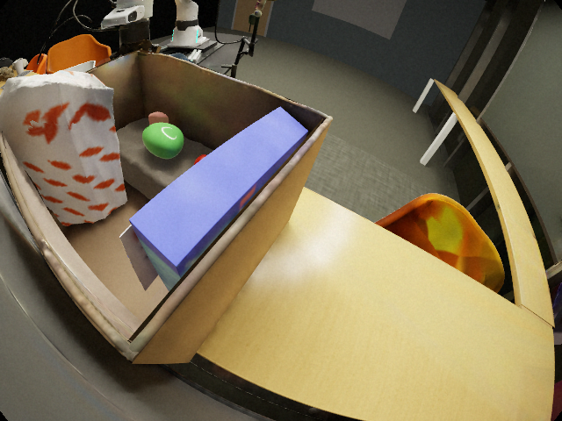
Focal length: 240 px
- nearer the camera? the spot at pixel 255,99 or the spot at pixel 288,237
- The spot at pixel 255,99
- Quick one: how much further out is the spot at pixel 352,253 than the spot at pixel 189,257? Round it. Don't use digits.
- Thirty-two centimetres
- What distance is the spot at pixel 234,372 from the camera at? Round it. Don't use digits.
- Thirty-one centimetres
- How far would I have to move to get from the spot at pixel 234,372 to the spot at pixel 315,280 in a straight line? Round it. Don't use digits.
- Twenty-three centimetres
